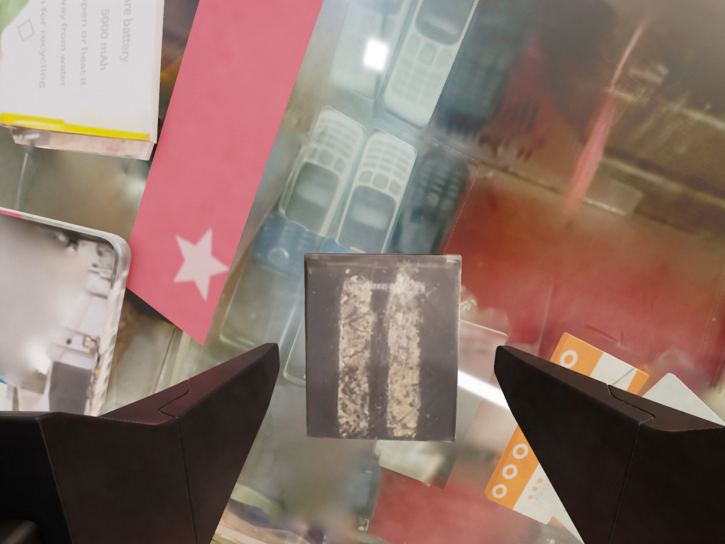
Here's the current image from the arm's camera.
<question>Shift the hand to face point column 388, row 402: how much over and up or down? A rough figure will do.</question>
<answer>0 cm to the right, 2 cm down</answer>
<question>In the wrist view, how should the gripper be shifted to sit in line with point column 112, row 22? A rough figure will do.</question>
<answer>10 cm to the left, 12 cm up</answer>
<question>How far ahead along the tool axis is the dark grey phone battery at column 378, row 335 from the TCP? A rough figure will do.</question>
<answer>1 cm</answer>
<question>what's the forward distance to point column 112, row 22 from the fingertips along the tool axis
A rough figure will do.</question>
<answer>3 cm</answer>
<question>What advance is still needed to bring the fingertips level with point column 346, row 363? A rough figure will do.</question>
<answer>1 cm</answer>
<question>What's the camera's distance to point column 388, row 402? A rough figure will do.</question>
<answer>12 cm</answer>
